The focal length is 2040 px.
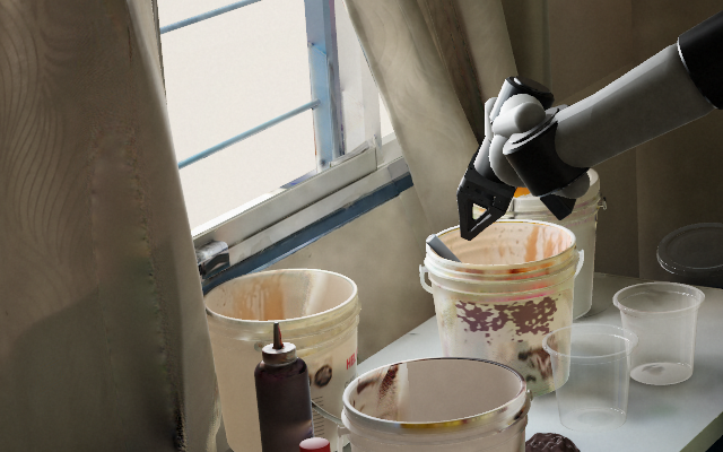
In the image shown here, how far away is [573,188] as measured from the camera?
2.169m

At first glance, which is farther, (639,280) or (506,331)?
(639,280)

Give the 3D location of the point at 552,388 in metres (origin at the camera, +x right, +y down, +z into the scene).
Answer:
(0.250, 0.211, 2.660)

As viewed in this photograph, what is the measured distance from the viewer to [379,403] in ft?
7.310

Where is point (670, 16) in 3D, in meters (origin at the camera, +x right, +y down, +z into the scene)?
(0.546, -0.370, 3.602)

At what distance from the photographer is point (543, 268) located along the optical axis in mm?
2588

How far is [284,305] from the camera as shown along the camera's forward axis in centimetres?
262.9

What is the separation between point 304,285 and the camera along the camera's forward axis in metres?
2.617

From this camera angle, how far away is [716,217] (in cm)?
367.1

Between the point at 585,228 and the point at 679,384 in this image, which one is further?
the point at 585,228

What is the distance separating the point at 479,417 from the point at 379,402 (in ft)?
0.626

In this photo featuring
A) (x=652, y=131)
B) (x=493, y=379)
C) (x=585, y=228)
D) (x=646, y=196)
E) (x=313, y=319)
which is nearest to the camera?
(x=652, y=131)

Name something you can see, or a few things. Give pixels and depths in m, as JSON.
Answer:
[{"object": "clear plastic cup", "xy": [677, 313], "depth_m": 2.611}, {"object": "window latch lever", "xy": [219, 259], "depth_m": 2.556}]

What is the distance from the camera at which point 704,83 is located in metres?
2.026

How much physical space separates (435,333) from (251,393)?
0.481 m

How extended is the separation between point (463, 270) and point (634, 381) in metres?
0.285

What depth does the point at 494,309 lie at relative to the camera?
2.595m

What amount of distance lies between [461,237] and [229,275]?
0.328 meters
